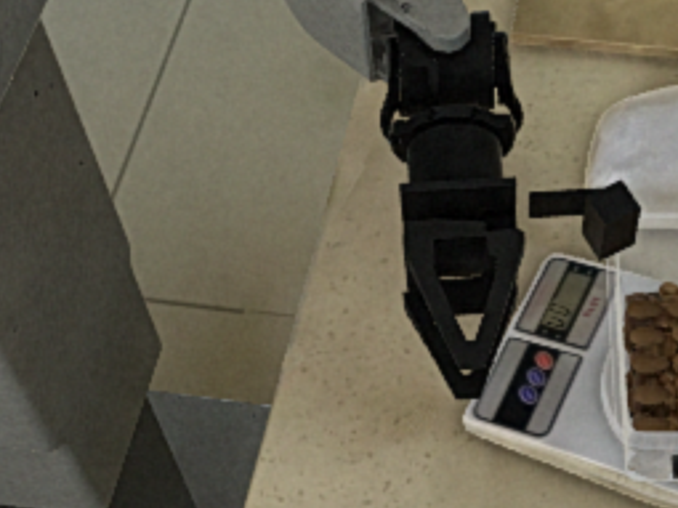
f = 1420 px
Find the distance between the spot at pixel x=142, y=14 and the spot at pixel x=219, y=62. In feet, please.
0.6 ft
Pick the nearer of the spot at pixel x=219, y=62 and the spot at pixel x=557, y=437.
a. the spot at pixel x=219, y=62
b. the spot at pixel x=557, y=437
b
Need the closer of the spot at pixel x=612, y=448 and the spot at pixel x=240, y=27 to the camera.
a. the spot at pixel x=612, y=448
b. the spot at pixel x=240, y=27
a
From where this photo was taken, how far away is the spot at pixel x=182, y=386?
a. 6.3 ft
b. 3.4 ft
a
